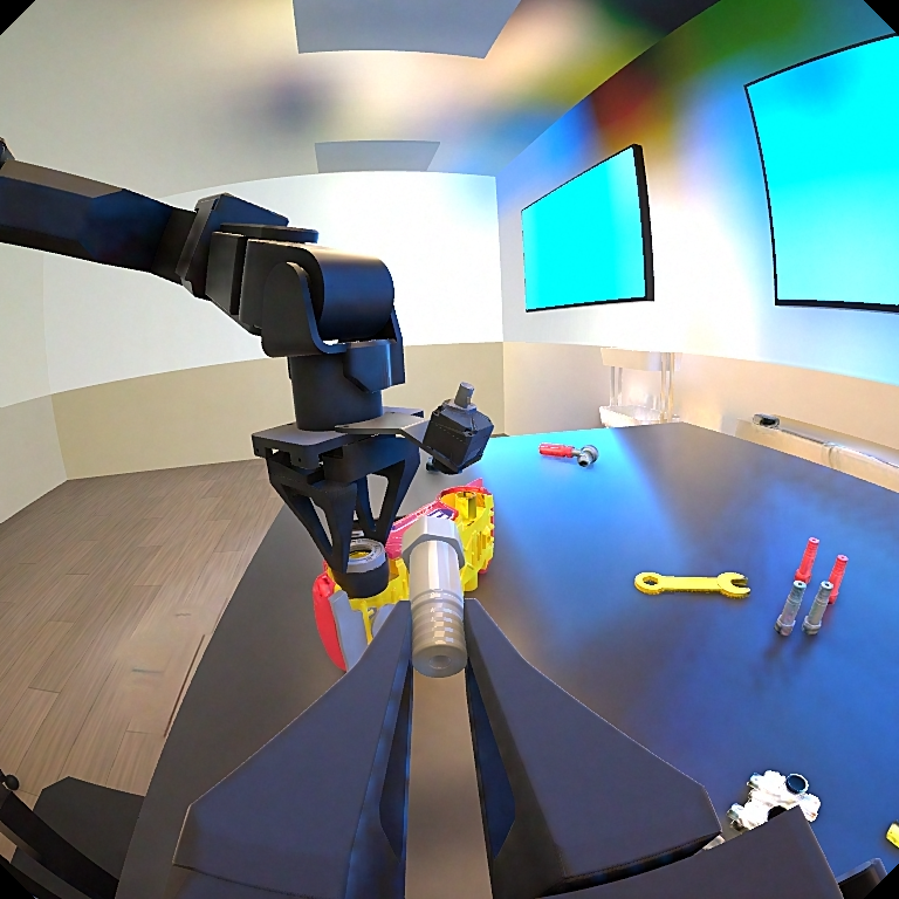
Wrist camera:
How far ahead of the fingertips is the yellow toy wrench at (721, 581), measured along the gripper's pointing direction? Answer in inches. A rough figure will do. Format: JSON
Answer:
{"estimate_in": 8}
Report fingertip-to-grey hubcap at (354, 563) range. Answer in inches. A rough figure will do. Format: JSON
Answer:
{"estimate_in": 7}
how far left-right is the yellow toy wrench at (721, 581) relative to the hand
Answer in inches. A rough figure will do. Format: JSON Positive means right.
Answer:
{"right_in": 12}
